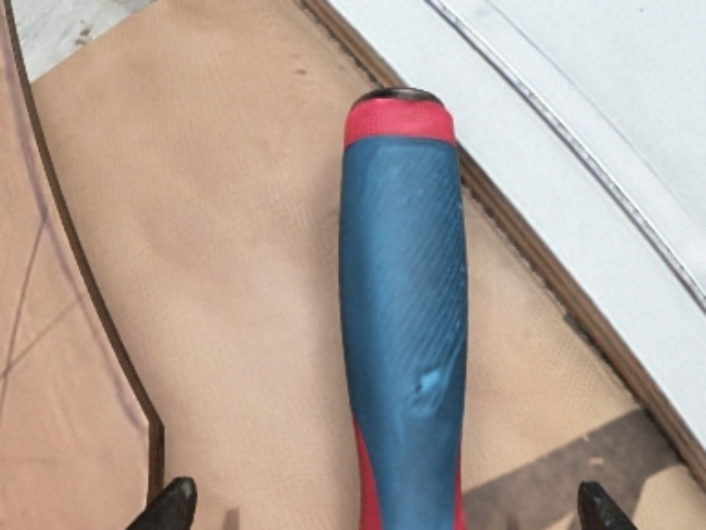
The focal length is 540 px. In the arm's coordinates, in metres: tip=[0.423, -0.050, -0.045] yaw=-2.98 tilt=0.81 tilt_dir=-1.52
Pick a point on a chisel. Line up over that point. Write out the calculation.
Chisel: at (399, 424)
Where the gripper would land: (376, 476)
Gap right in the picture: about 0.005 m
Gap up in the picture: about 0.012 m
Picture right, in the arm's axes = (cos(yaw), sin(yaw)) = (cos(-2.98), sin(-2.98)) = (-0.987, -0.161)
Picture up, in the arm's axes = (-sin(yaw), cos(yaw)) = (0.161, -0.987)
Move = gap right * picture right + gap up * picture up = 0.005 * (-0.987, -0.161) + 0.012 * (0.161, -0.987) = (-0.003, -0.013) m
Target = tip + move = (0.423, -0.050) + (-0.003, -0.013) = (0.420, -0.063) m
Distance to move = sqrt((-0.003)^2 + (-0.013)^2) = 0.013 m
Lined up before the move (within 0.02 m)? 0.013 < 0.02, so yes
